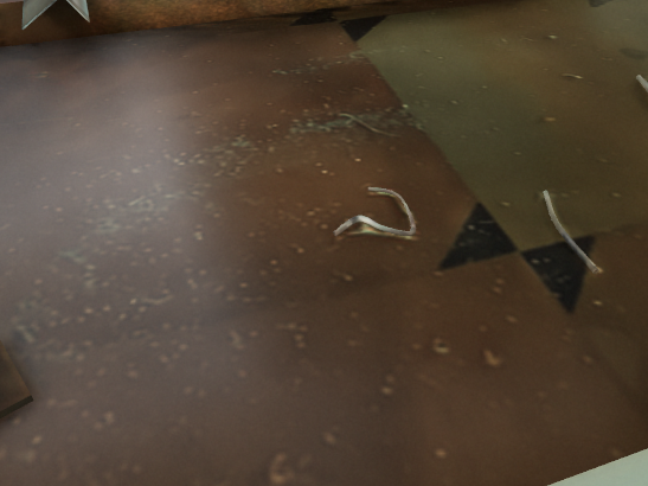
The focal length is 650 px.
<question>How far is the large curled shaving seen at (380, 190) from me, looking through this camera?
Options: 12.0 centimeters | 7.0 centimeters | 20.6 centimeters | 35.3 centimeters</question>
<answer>35.3 centimeters</answer>
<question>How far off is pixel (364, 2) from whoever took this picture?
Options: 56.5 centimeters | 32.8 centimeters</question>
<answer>56.5 centimeters</answer>
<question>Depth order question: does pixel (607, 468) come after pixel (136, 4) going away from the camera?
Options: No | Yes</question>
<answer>No</answer>
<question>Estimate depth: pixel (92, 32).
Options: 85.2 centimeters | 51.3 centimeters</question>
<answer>51.3 centimeters</answer>
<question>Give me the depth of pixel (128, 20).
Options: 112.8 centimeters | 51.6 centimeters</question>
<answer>51.6 centimeters</answer>
